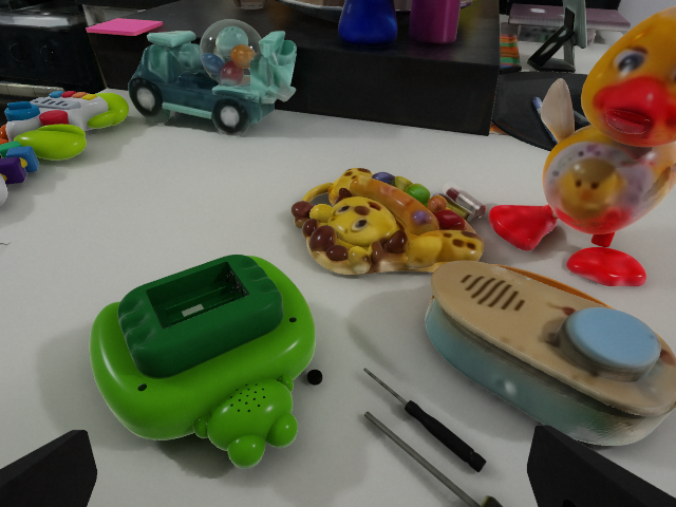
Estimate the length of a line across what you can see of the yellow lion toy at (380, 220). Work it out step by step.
Physical span: about 14.2 cm
Endpoints: (293, 223), (462, 218)
Apparent span = sqrt((462 - 293)^2 + (223 - 218)^2) = 169 px
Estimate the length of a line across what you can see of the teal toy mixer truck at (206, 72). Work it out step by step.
Physical span: about 19.1 cm
Endpoints: (140, 61), (295, 88)
Apparent span = sqrt((295 - 140)^2 + (88 - 61)^2) = 157 px
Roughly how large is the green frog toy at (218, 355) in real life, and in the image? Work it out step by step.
Physical span: about 11.7 cm
Endpoints: (90, 328), (300, 373)
Apparent span = sqrt((300 - 90)^2 + (373 - 328)^2) = 215 px
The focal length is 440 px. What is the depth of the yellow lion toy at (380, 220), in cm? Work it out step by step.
Depth = focal length * physical span / apparent span = 440 * 14.2 / 169 = 37.0 cm
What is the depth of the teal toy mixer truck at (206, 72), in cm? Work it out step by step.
Depth = focal length * physical span / apparent span = 440 * 19.1 / 157 = 53.5 cm
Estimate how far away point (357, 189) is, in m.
0.393
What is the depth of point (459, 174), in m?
0.469
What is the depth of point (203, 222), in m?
0.390
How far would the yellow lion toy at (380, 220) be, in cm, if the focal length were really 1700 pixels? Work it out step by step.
Depth = focal length * physical span / apparent span = 1700 * 14.2 / 169 = 142.8 cm
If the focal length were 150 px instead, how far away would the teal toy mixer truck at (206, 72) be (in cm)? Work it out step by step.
Depth = focal length * physical span / apparent span = 150 * 19.1 / 157 = 18.2 cm
